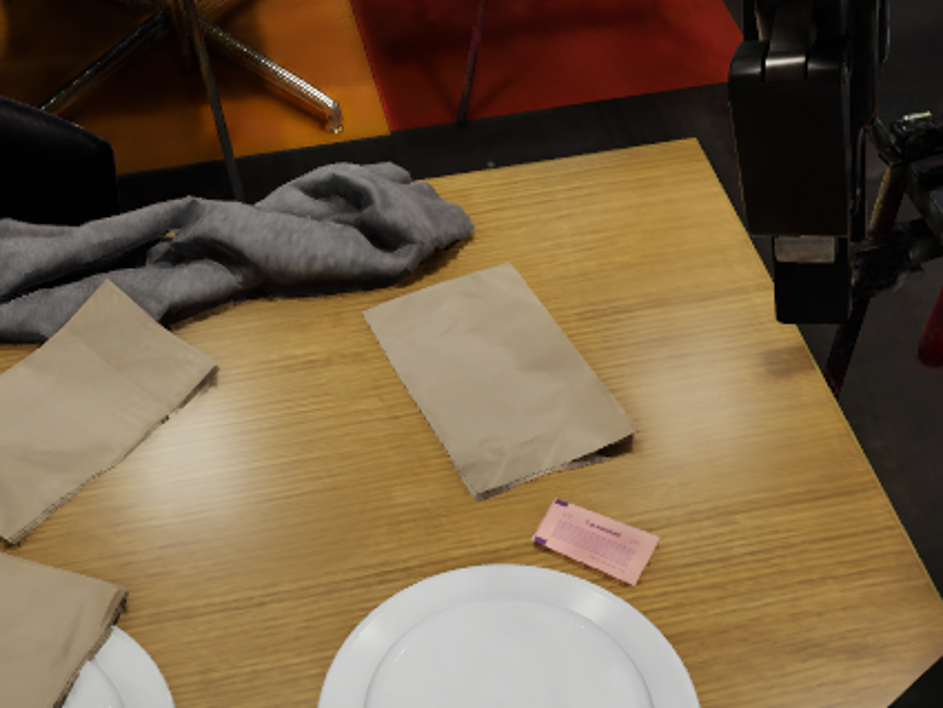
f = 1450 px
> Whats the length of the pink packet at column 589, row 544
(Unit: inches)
~2.3 inches
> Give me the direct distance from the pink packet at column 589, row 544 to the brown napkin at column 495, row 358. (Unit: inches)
~5.8 inches
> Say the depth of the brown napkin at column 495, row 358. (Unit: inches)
~34.1 inches
